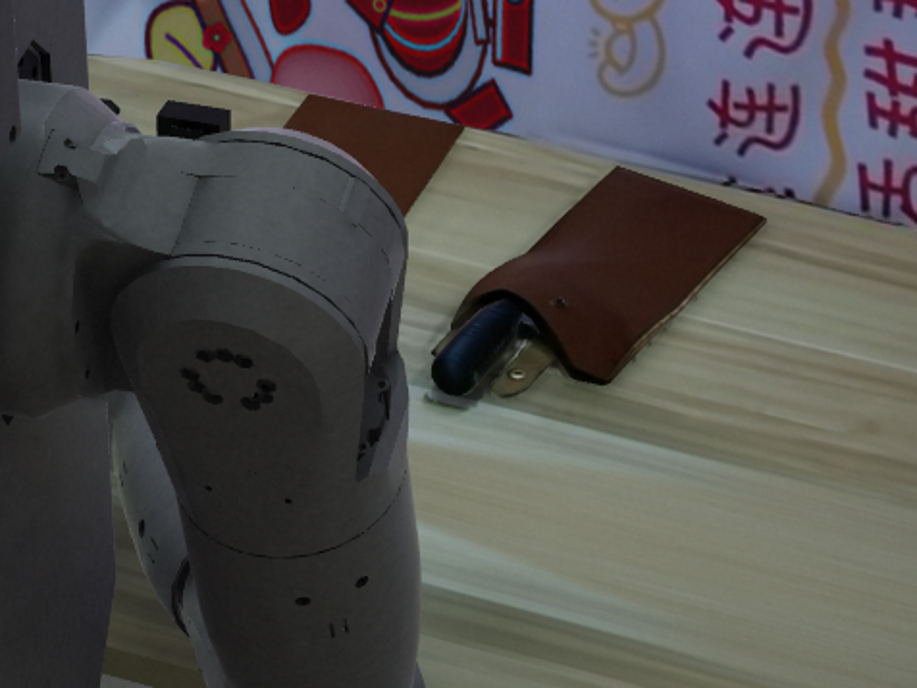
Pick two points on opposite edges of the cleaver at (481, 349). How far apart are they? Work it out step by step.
Real span ≈ 3.2 cm
Endpoints: (460, 329), (496, 364)
Apparent span = √((496 − 460)² + (364 − 329)²) = 50 px
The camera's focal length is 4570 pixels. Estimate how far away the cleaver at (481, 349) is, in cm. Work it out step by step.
Depth = focal length × real span ÷ apparent span = 4570 × 3.2 ÷ 50 = 292.5 cm
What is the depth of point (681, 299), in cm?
298.7
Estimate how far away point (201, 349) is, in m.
2.06
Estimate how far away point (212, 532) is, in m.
2.18
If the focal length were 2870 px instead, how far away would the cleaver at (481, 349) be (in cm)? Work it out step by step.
Depth = focal length × real span ÷ apparent span = 2870 × 3.2 ÷ 50 = 183.7 cm
